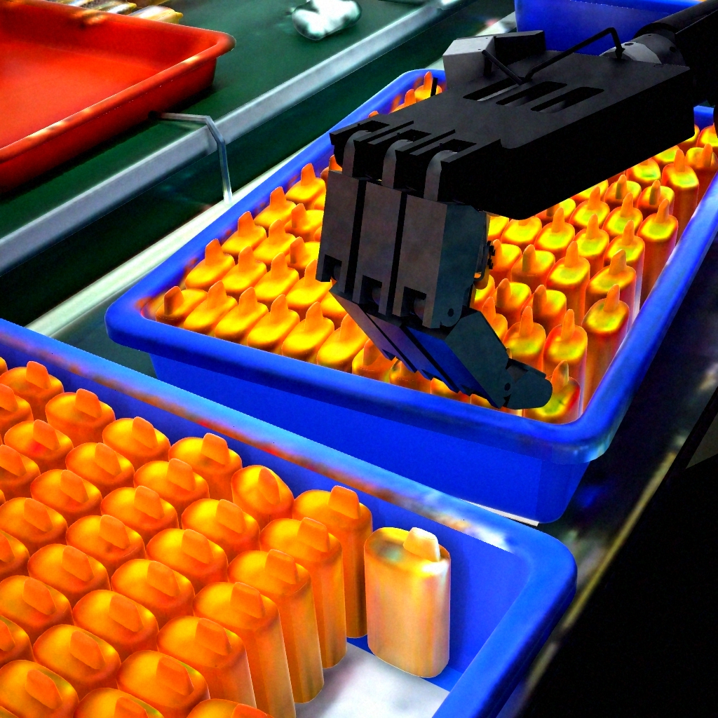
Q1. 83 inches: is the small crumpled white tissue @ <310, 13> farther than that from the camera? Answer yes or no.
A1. No.

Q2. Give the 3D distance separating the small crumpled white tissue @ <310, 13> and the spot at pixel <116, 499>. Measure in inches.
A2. 28.2

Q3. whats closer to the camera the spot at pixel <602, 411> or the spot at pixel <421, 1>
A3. spot at pixel <602, 411>

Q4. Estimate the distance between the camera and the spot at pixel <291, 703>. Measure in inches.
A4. 20.8

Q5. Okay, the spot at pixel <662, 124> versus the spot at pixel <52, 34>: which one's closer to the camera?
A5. spot at pixel <662, 124>

